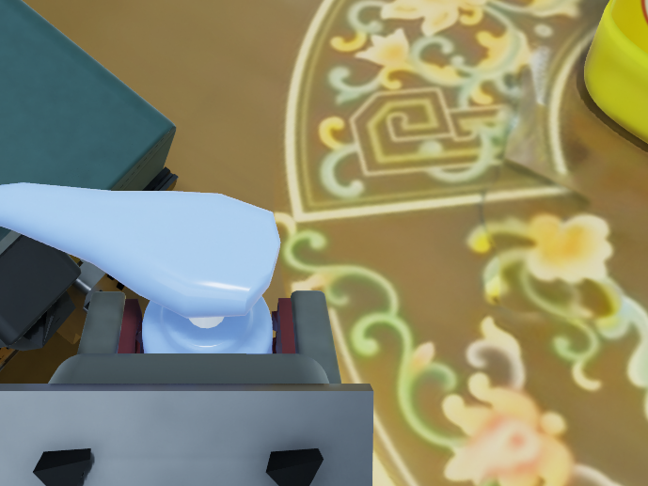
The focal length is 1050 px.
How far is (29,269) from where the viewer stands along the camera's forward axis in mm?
221

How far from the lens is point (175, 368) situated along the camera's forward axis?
8.6cm

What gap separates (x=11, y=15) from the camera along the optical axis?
0.923 feet

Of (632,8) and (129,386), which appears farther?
(632,8)

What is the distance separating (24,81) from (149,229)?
0.515ft

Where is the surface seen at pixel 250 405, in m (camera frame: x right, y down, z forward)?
(-0.005, 0.011, 0.074)

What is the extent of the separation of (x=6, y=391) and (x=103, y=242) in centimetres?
6.1

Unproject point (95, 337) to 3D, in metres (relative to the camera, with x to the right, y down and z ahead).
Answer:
(-0.034, 0.014, 0.156)

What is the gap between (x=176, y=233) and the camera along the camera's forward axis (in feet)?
0.439

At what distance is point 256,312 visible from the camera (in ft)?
0.520

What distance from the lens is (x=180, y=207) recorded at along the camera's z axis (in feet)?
0.445

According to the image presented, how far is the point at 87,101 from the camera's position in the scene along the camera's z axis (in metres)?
0.278

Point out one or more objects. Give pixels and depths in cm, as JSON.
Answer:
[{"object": "blue pump cap", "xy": [154, 253], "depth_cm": 13.2}]

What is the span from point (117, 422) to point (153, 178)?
0.778ft

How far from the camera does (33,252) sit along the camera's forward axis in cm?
22.2
